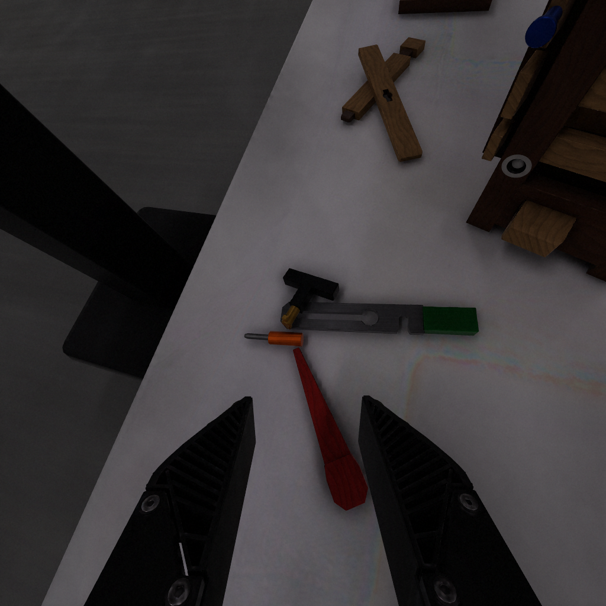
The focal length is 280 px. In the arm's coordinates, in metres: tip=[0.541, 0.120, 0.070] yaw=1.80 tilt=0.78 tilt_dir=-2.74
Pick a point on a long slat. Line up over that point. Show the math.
Long slat: pixel (374, 70)
Going straight down, the gripper lands at: (322, 416)
Offset right in the image ≈ 0.068 m
Offset up in the image ≈ 0.348 m
Image right, in the arm's axes = (cos(yaw), sin(yaw)) = (cos(1.80), sin(1.80)) = (-0.227, 0.974)
Image up, in the arm's axes = (-sin(yaw), cos(yaw)) = (-0.974, -0.227)
Move = offset right · image right + offset up · image up = 0.068 · (-0.227, 0.974) + 0.348 · (-0.974, -0.227) = (-0.354, -0.013) m
Target = tip + move = (0.541, 0.120) + (-0.354, -0.013) = (0.187, 0.107) m
Distance to move = √((-0.354)² + (-0.013)²) = 0.354 m
Lined up already (within 0.02 m)? 0.354 ≥ 0.02, so no
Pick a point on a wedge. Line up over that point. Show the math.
Wedge: pixel (334, 445)
Going straight down, the gripper lands at: (322, 416)
Offset right in the image ≈ 0.006 m
Offset up in the image ≈ -0.018 m
Image right, in the arm's axes = (cos(yaw), sin(yaw)) = (cos(1.80), sin(1.80)) = (-0.227, 0.974)
Image up, in the arm's axes = (-sin(yaw), cos(yaw)) = (-0.974, -0.227)
Move = offset right · image right + offset up · image up = 0.006 · (-0.227, 0.974) + (-0.018) · (-0.974, -0.227) = (0.016, 0.010) m
Target = tip + move = (0.541, 0.120) + (0.016, 0.010) = (0.557, 0.130) m
Distance to move = √(0.016² + 0.010²) = 0.019 m
Lined up already (within 0.02 m)? 0.019 < 0.02, so yes
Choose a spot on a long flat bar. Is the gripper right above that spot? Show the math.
Long flat bar: pixel (425, 316)
Going straight down, the gripper lands at: (322, 416)
Offset right in the image ≈ 0.075 m
Offset up in the image ≈ 0.066 m
Image right, in the arm's axes = (cos(yaw), sin(yaw)) = (cos(1.80), sin(1.80)) = (-0.227, 0.974)
Image up, in the arm's axes = (-sin(yaw), cos(yaw)) = (-0.974, -0.227)
Move = offset right · image right + offset up · image up = 0.075 · (-0.227, 0.974) + 0.066 · (-0.974, -0.227) = (-0.081, 0.058) m
Target = tip + move = (0.541, 0.120) + (-0.081, 0.058) = (0.460, 0.178) m
Distance to move = √((-0.081)² + 0.058²) = 0.100 m
Lined up (within 0.02 m)? 0.100 ≥ 0.02, so no
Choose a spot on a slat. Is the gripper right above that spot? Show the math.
Slat: pixel (395, 60)
Going straight down, the gripper lands at: (322, 416)
Offset right in the image ≈ 0.094 m
Offset up in the image ≈ 0.371 m
Image right, in the arm's axes = (cos(yaw), sin(yaw)) = (cos(1.80), sin(1.80)) = (-0.227, 0.974)
Image up, in the arm's axes = (-sin(yaw), cos(yaw)) = (-0.974, -0.227)
Move = offset right · image right + offset up · image up = 0.094 · (-0.227, 0.974) + 0.371 · (-0.974, -0.227) = (-0.383, 0.007) m
Target = tip + move = (0.541, 0.120) + (-0.383, 0.007) = (0.158, 0.127) m
Distance to move = √((-0.383)² + 0.007²) = 0.383 m
Lined up (within 0.02 m)? 0.383 ≥ 0.02, so no
